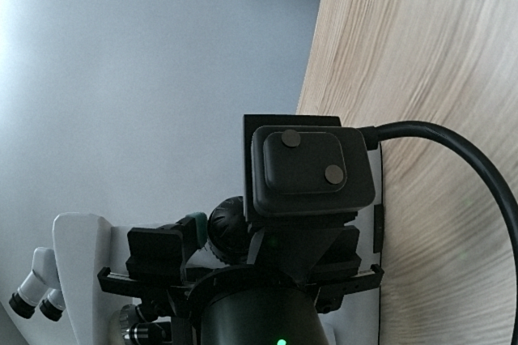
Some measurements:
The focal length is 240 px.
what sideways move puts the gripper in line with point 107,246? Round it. 14 cm to the left
